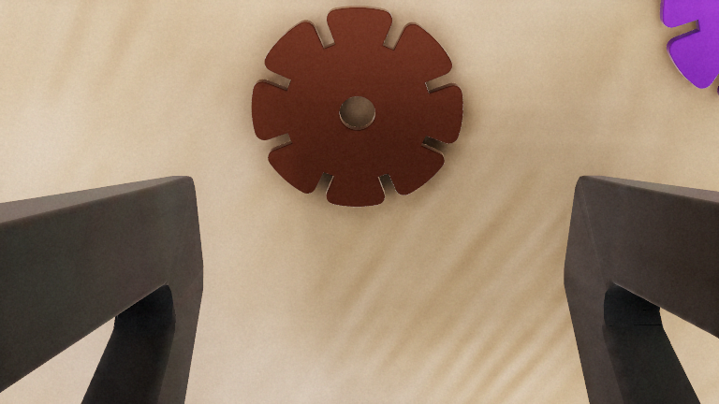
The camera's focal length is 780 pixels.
What's the distance from my viewpoint to the brown snowflake block at pixel (409, 100)? Measure in centimetres. Roughly is fine. -> 12
Which is closest to the camera between pixel (505, 334) and pixel (112, 298)? -> pixel (112, 298)
farther from camera: pixel (81, 93) than pixel (484, 354)? Write 1 for yes and 0 for no. -> 0
